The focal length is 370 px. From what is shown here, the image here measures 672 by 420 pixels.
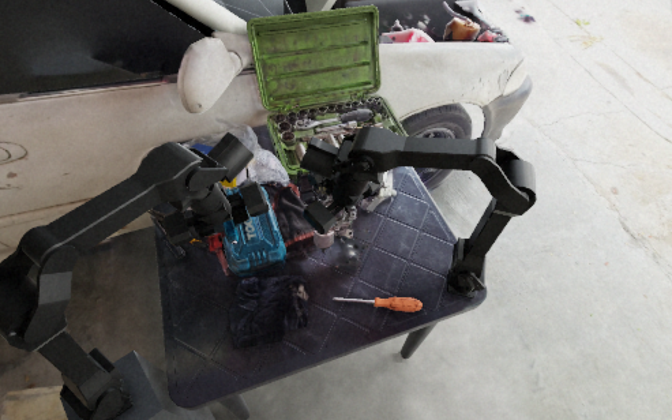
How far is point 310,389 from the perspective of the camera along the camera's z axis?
1339mm

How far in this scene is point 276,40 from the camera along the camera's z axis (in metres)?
1.064

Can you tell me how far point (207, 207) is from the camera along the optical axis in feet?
2.011

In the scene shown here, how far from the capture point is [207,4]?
975 mm

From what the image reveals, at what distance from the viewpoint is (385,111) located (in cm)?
120.9

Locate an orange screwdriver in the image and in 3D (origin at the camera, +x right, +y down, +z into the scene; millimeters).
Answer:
(406, 306), at (162, 218, 838)

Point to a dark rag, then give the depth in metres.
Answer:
(284, 296), 0.845 metres

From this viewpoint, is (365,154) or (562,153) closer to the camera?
(365,154)

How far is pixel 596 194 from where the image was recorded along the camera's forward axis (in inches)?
80.49

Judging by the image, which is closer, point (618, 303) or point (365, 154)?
point (365, 154)

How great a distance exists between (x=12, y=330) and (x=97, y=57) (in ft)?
2.617

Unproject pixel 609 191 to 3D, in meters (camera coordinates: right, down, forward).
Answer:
(1.560, -0.105, 2.066)

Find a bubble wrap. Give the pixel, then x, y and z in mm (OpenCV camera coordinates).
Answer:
(266,171), at (-180, -102, 972)

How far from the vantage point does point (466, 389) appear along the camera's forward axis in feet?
4.536

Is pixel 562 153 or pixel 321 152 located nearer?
pixel 321 152

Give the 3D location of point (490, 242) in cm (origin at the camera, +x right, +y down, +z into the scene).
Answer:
(29.8, 6.2, 70.8)

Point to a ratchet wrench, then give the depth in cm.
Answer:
(357, 113), 116.4 cm

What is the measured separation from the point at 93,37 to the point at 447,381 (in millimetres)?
1558

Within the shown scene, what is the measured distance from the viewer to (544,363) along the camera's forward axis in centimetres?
147.3

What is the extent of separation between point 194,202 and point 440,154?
39.2 centimetres

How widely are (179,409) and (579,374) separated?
4.874ft
